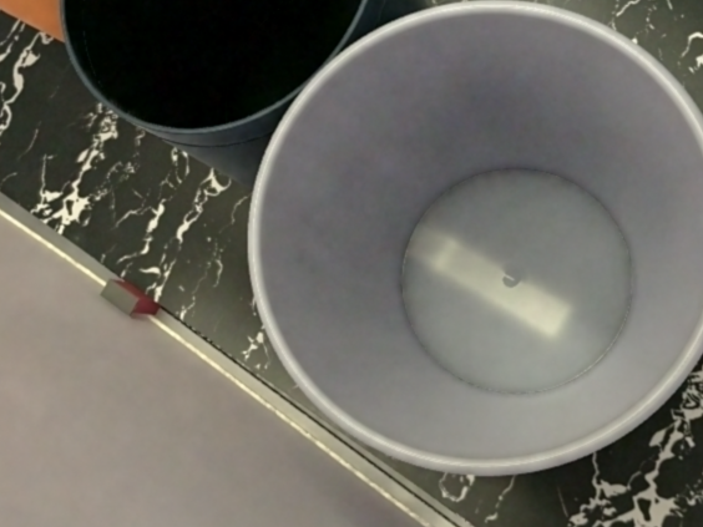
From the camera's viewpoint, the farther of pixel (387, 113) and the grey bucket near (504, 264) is the grey bucket near (504, 264).
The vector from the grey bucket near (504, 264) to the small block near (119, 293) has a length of 36.2 centimeters.
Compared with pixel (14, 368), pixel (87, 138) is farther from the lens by 31.7 centimeters.
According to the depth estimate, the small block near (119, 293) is 72.4 centimeters from the camera.
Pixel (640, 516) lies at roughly 59.8 centimeters from the camera.
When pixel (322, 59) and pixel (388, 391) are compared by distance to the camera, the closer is pixel (388, 391).
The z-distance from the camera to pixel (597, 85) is 43.4 centimeters.
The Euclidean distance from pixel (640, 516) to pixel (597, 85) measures 34.8 centimeters.
